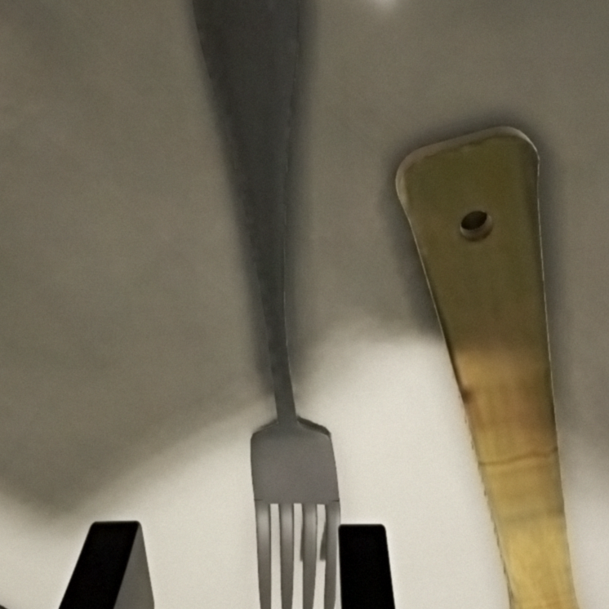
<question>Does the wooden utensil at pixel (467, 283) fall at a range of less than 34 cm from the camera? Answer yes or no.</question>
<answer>Yes.</answer>
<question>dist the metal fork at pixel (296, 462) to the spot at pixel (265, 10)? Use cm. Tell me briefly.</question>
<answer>Estimated: 12.5 cm.</answer>
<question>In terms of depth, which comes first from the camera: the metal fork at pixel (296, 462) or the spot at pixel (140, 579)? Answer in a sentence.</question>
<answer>I'd say the spot at pixel (140, 579).</answer>
